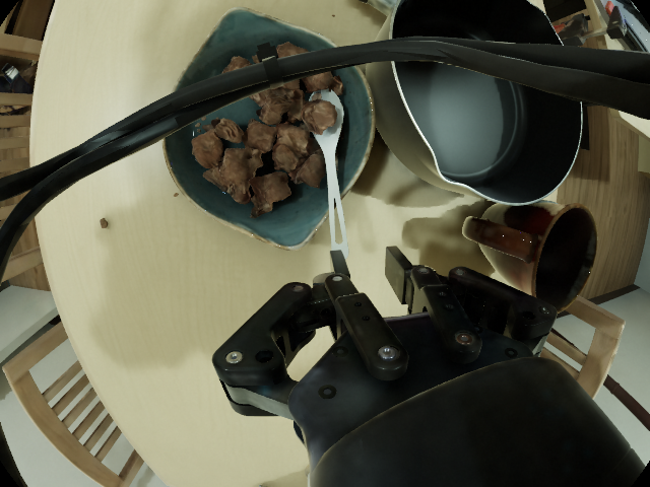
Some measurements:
Would the surface at (105, 285) be more than 170 millimeters from the camera in this shot? Return a boolean.
true
How far are the chair at (51, 340) and the surface at (589, 270) from each other? [millimeters]
873 millimeters
Nearer to camera: the chair at (51, 340), or the spoon at (333, 191)?
the spoon
